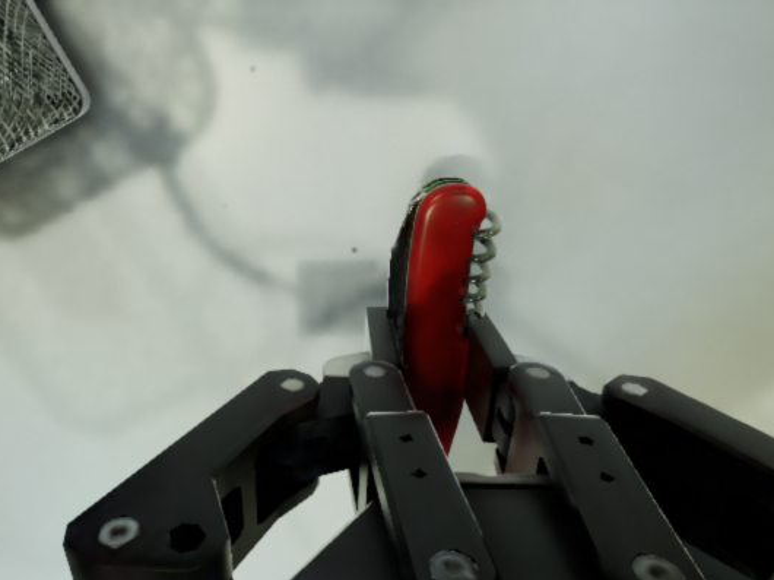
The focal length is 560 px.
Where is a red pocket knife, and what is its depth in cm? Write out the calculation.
Position in the image: (419, 316)
Opposite edges: (387, 302), (476, 321)
Size in pixels = √((476 − 387)² + (321 − 302)²) = 91 px
True size ≈ 2.4 cm
Depth = focal length × true size ÷ size in pixels = 560 × 2.4 ÷ 91 = 14.8 cm
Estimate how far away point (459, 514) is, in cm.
7.8
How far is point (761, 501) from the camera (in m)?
0.096
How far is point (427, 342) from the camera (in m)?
0.153
